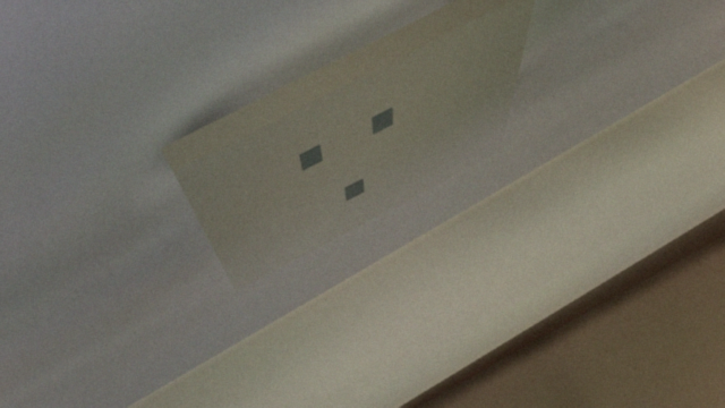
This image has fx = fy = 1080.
1. Tell me the distance between the camera and the cream wall socket seen at <412, 83>. I need it in mm.
218 millimetres
2. I want to know how far the spot at pixel <655, 176> is from the camera. I need it in mm.
194 millimetres
3. Compute the depth of the spot at pixel <368, 210> in camera coordinates. I need it in mm.
271 millimetres
4. i need the depth for the spot at pixel <588, 198>
I need it in mm.
192 millimetres
5. Find the distance between the spot at pixel <196, 156> and the camera. I need it in mm.
199 millimetres
6. hey which is further back, the spot at pixel <654, 171> or the spot at pixel <435, 94>
The spot at pixel <435, 94>
